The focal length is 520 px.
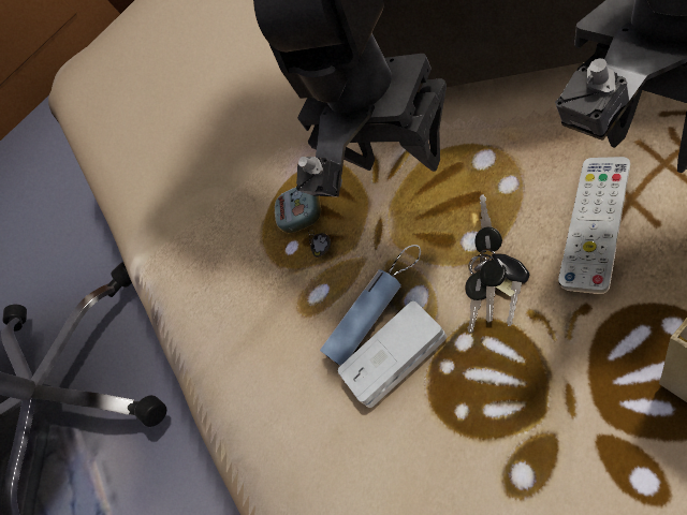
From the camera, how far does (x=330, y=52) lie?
0.382 metres

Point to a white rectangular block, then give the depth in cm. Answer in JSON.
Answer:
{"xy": [379, 359], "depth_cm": 52.6}

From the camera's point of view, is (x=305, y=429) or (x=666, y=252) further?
(x=305, y=429)

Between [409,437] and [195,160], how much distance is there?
574mm

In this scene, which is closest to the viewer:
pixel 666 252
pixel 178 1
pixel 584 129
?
pixel 584 129

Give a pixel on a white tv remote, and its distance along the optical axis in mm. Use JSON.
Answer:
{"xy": [595, 261], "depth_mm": 476}

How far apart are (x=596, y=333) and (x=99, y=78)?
111.3cm

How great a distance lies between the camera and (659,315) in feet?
1.498

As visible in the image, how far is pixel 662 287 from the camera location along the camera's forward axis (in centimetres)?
46.7

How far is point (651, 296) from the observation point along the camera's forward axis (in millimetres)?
467

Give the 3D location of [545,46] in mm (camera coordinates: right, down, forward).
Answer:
(213, -222, 549)

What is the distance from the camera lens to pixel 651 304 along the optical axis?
0.464m

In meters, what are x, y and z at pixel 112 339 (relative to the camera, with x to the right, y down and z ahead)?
(-0.614, 0.218, 1.385)

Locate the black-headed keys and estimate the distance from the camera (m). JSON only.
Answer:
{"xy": [493, 277], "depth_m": 0.525}

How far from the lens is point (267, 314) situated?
640 millimetres

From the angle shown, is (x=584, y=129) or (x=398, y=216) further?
(x=398, y=216)

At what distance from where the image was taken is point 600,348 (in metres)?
0.462

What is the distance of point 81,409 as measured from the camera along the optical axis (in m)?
1.322

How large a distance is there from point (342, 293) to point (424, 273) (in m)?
0.099

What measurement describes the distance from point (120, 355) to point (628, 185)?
4.060 ft
